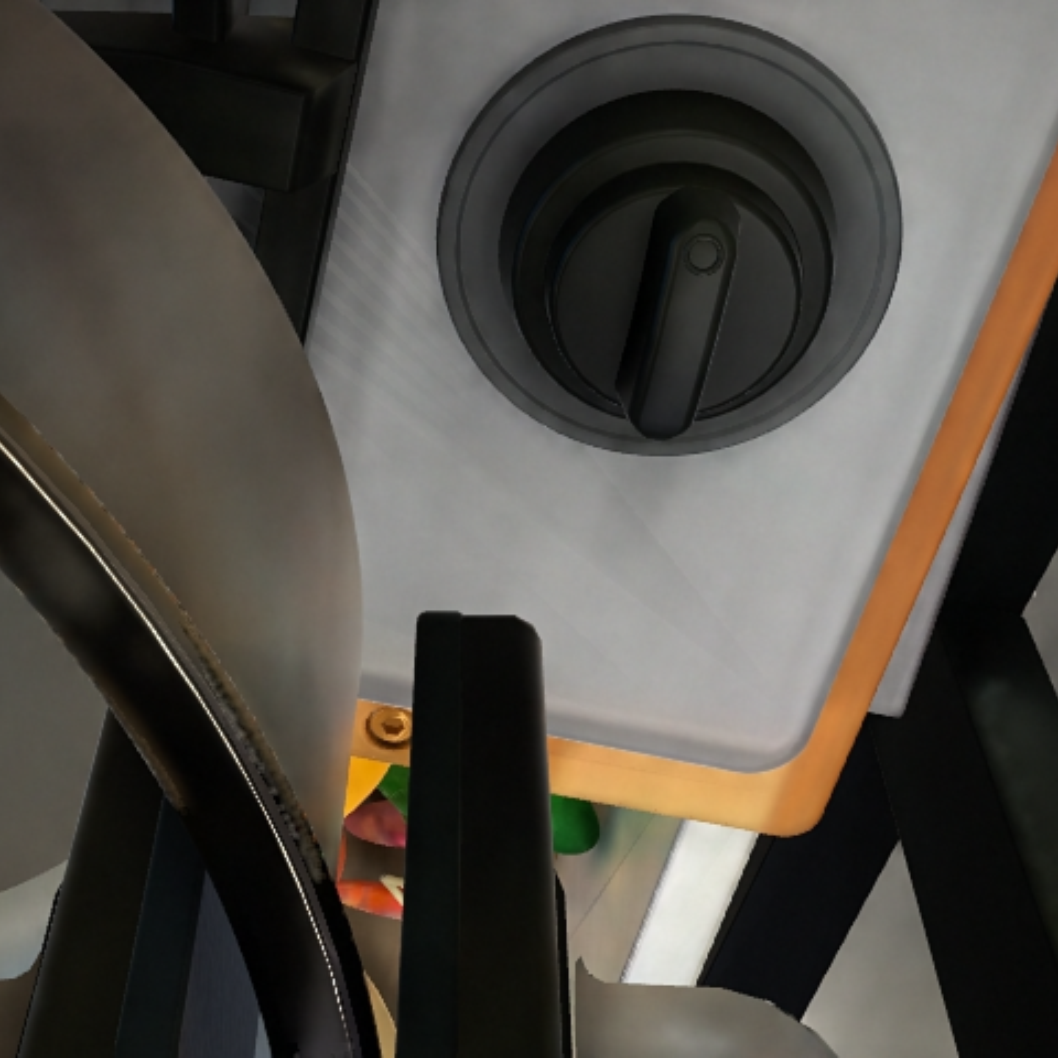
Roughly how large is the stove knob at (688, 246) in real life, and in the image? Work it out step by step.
Physical span ~ 3.5 cm
Endpoints: (520, 331), (824, 179)
Span in the image = sqrt((824 - 520)**2 + (331 - 179)**2) = 340 px
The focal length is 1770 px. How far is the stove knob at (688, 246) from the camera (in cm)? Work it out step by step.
Distance from the camera = focal length * physical span / span in the image = 1770 * 3.5 / 340 = 18.2 cm
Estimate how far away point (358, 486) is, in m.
0.206
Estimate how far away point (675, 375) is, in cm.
17.3
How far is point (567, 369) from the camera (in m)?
0.187
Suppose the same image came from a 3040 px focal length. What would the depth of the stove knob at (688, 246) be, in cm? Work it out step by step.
Distance from the camera = focal length * physical span / span in the image = 3040 * 3.5 / 340 = 31.3 cm
